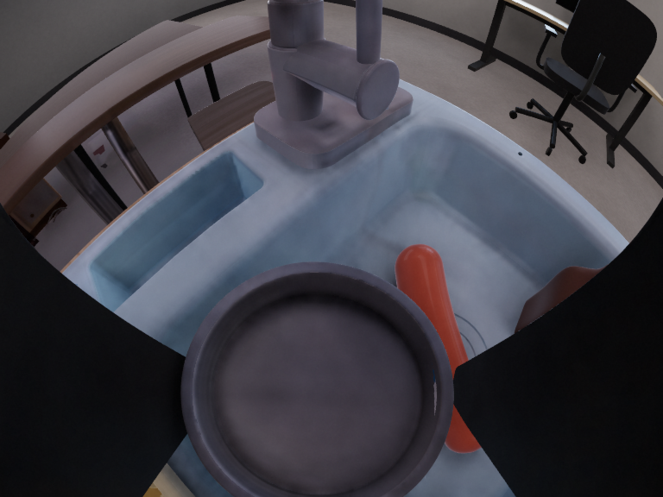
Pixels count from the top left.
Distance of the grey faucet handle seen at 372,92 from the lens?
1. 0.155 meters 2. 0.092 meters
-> 2
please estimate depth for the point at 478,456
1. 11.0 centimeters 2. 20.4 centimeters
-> 1
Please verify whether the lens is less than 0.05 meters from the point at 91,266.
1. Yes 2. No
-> 2
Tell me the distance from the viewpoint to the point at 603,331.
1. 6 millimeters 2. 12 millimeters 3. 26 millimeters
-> 3
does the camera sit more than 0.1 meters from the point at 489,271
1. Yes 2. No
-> 1
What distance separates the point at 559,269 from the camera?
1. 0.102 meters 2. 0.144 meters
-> 2
